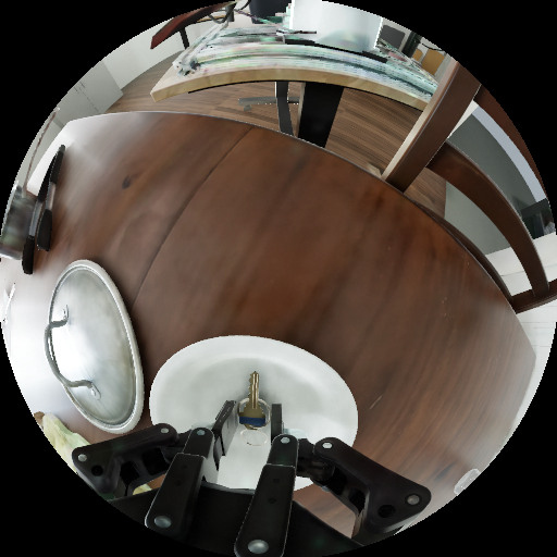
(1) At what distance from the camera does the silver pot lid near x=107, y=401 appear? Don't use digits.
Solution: one hundred eight millimetres
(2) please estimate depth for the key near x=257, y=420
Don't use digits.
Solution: one hundred seven millimetres
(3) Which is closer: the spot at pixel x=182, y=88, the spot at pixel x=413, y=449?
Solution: the spot at pixel x=413, y=449
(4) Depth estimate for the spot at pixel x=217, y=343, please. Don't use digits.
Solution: ninety-seven millimetres
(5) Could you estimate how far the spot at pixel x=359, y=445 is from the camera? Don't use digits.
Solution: one hundred eighteen millimetres
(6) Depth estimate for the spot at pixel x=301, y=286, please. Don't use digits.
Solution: one hundred thirty-six millimetres
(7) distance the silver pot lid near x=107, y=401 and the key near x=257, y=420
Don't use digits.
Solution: one hundred fifty-five millimetres
